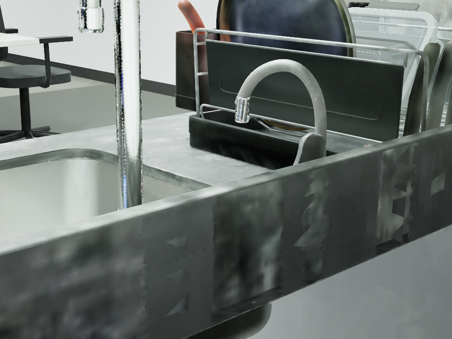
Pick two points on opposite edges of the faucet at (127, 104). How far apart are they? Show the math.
Real span ≈ 1.9 cm
Edge pixels: (115, 105), (141, 104)
Span in pixels = √((141 − 115)² + (105 − 104)²) = 26 px
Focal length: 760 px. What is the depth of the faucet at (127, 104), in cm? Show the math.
Distance from the camera = focal length × real span / span in pixels = 760 × 1.9 / 26 = 55.5 cm
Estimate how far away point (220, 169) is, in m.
0.97
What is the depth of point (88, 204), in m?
1.09
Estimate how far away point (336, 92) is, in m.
0.88
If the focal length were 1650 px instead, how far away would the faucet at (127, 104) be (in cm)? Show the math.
Distance from the camera = focal length × real span / span in pixels = 1650 × 1.9 / 26 = 120.6 cm
